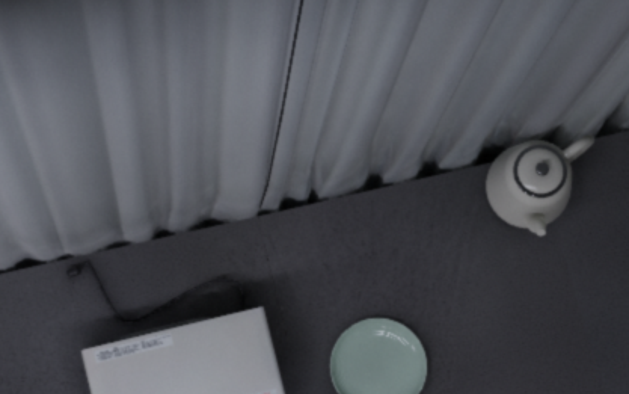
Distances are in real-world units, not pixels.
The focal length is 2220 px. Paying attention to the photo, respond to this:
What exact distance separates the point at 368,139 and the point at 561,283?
0.702 metres

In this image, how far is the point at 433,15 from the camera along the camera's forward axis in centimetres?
337.0

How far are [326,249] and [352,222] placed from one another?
7.7cm

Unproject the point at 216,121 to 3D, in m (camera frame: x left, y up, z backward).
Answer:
(0.161, 0.124, -3.638)

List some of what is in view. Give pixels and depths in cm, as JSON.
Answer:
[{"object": "white toaster oven", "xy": [144, 369], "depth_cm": 421.7}, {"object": "kettle", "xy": [525, 168], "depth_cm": 433.8}, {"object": "light green plate", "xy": [368, 347], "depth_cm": 445.1}]

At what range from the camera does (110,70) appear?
301.2 centimetres

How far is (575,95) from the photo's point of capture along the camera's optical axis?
13.308 feet

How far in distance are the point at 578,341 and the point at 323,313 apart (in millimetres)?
521

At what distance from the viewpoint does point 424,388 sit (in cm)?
444.6

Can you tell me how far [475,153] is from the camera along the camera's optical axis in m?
4.490

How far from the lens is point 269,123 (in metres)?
3.625

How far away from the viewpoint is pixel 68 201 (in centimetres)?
382.0

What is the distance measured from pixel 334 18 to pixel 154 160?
0.746 m

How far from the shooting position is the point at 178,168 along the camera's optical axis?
12.479 feet

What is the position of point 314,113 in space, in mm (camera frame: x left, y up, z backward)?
(0, 140, -3746)
